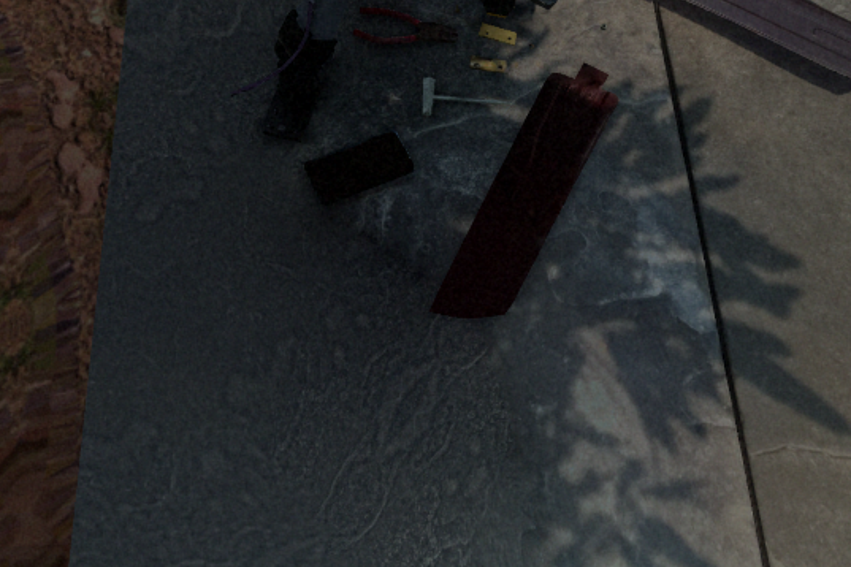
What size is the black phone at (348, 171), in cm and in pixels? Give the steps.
Actual size ≈ 16.5 cm
Opposite edges: (312, 185), (405, 150)
Size in the image = √((405 - 312)² + (185 - 150)²) = 99 px
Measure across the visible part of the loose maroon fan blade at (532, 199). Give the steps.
Actual size ≈ 11.9 cm
Opposite edges: (494, 180), (559, 213)
Size in the image = √((559 - 494)² + (213 - 180)²) = 73 px
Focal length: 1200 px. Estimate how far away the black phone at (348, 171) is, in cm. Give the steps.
Distance = focal length · actual size / size in the image = 1200 · 16.5 / 99 = 200.0 cm
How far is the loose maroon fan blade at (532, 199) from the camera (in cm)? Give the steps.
Distance = focal length · actual size / size in the image = 1200 · 11.9 / 73 = 195.6 cm
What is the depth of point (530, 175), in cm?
195.8
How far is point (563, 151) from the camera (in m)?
1.979
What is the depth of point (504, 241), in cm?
189.7
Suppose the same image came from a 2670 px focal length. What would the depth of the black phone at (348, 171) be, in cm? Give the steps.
Distance = focal length · actual size / size in the image = 2670 · 16.5 / 99 = 445.0 cm
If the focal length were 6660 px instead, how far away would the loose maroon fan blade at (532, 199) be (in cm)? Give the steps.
Distance = focal length · actual size / size in the image = 6660 · 11.9 / 73 = 1085.7 cm
